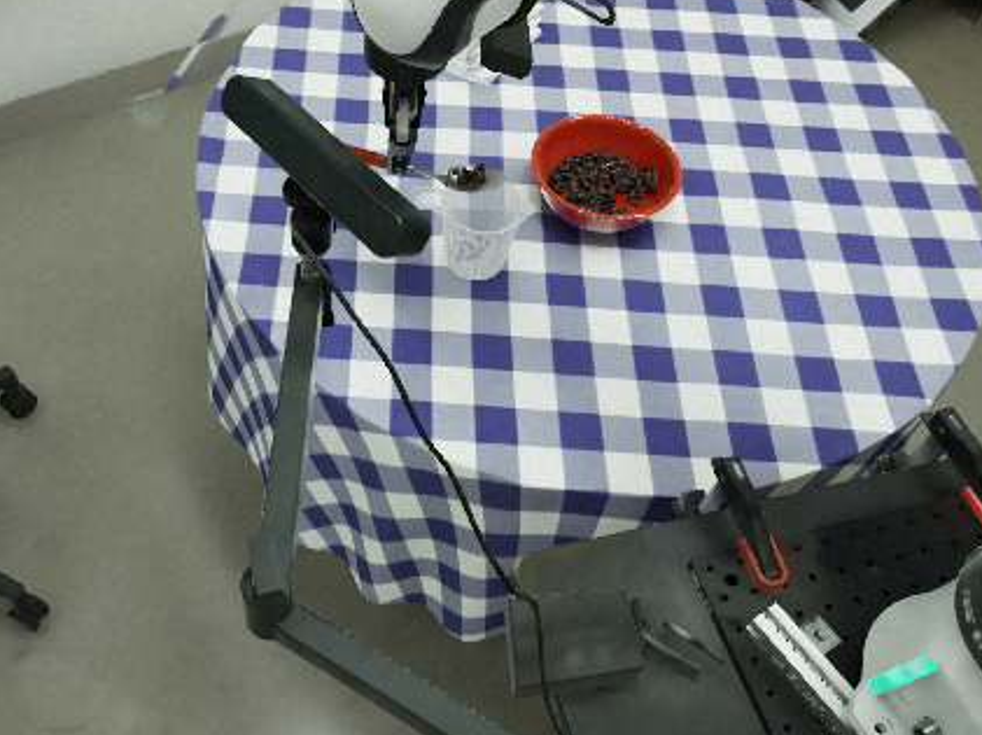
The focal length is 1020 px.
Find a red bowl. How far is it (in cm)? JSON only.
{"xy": [577, 131], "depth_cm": 116.8}
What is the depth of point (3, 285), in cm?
202.1
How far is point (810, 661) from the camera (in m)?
0.750
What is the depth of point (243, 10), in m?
2.312
